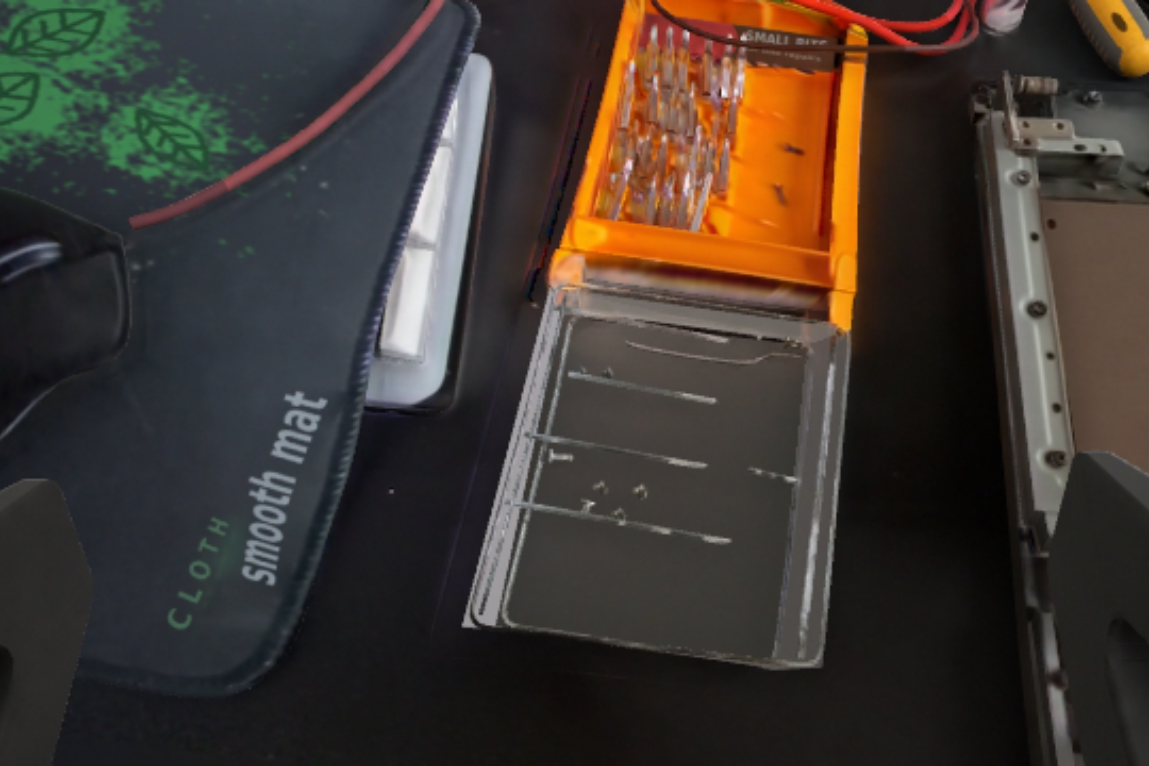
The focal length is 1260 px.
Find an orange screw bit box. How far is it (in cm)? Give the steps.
Location: (735, 175)
Endpoints: (544, 312), (851, 355)
Size in the image = √((851 − 544)² + (355 − 312)²) = 310 px
Real size ≈ 9.5 cm
Distance from the camera = focal length × real size / size in the image = 1260 × 9.5 / 310 = 38.6 cm
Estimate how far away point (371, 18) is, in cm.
41.8
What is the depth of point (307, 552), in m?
0.352
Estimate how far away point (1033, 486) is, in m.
0.344
